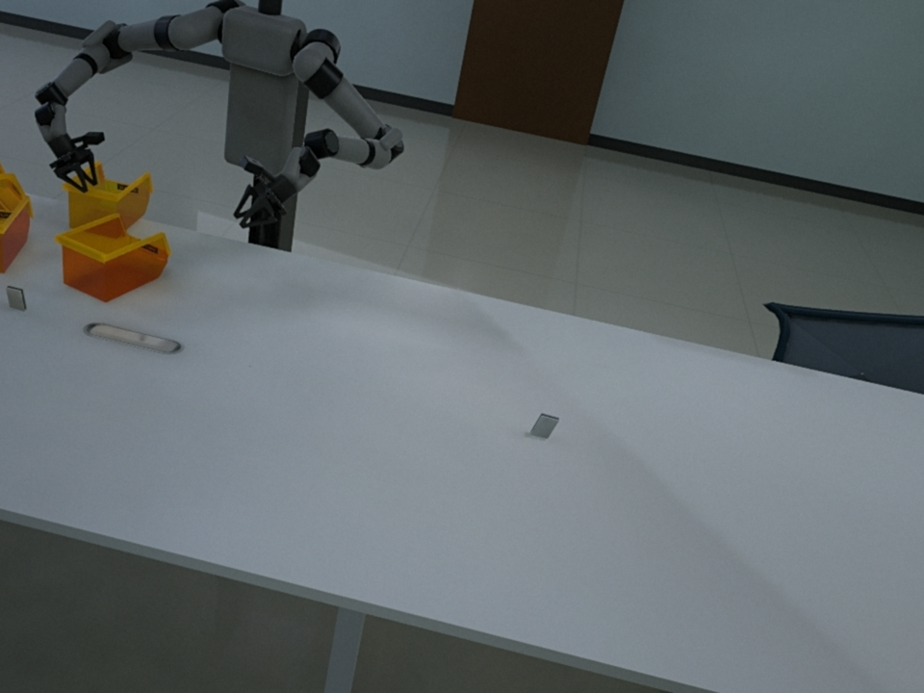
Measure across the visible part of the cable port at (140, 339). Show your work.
Physical size ≈ 23.1 cm
Opposite edges: (83, 326), (183, 350)
Size in the image = √((183 - 83)² + (350 - 326)²) = 103 px
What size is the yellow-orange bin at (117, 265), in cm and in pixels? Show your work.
Physical size ≈ 25.1 cm
Opposite edges: (63, 275), (166, 237)
Size in the image = √((166 - 63)² + (275 - 237)²) = 110 px
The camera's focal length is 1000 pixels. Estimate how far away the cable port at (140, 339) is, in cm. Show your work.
Depth = focal length × physical size / size in the image = 1000 × 23.1 / 103 = 224.3 cm
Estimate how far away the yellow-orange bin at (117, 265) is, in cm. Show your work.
Depth = focal length × physical size / size in the image = 1000 × 25.1 / 110 = 228.2 cm
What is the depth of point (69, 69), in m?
2.54
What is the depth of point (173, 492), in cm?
175.6
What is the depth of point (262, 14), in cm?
249.0
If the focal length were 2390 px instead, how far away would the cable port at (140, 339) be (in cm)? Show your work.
Depth = focal length × physical size / size in the image = 2390 × 23.1 / 103 = 536.0 cm
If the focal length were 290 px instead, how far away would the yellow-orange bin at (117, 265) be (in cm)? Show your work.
Depth = focal length × physical size / size in the image = 290 × 25.1 / 110 = 66.2 cm
